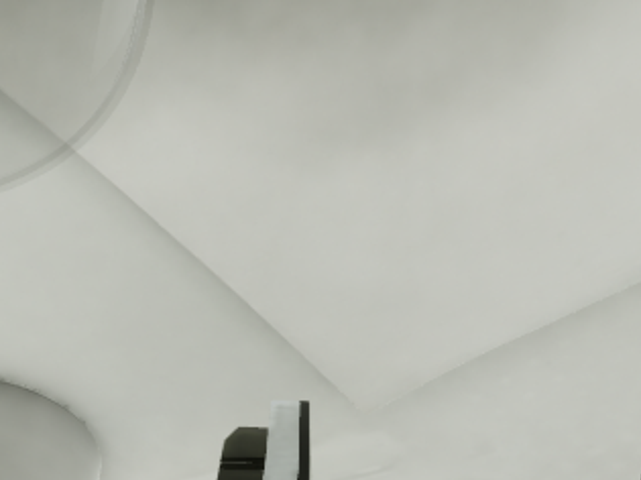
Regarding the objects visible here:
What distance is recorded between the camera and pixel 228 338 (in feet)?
0.962

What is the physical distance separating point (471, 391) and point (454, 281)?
2.37 inches

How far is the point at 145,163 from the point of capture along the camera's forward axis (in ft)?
0.779

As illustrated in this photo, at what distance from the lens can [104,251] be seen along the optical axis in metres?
0.269

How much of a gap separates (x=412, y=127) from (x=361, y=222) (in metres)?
0.030

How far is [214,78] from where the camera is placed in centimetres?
22.4

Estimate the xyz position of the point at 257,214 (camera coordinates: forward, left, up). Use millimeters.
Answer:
(249, 16, 6)

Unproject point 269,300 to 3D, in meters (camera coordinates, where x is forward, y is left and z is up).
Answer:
(0.267, 0.014, -0.017)

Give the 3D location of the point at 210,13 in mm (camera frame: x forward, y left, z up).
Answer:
(213, 24, 48)

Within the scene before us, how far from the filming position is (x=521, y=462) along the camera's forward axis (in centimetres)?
33.7

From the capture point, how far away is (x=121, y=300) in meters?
0.282

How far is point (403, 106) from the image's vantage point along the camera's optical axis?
22.9cm

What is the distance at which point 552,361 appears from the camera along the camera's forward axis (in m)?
0.300

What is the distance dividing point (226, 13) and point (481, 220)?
3.31 inches

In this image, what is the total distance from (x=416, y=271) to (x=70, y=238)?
96 millimetres

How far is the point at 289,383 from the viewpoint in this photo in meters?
0.308
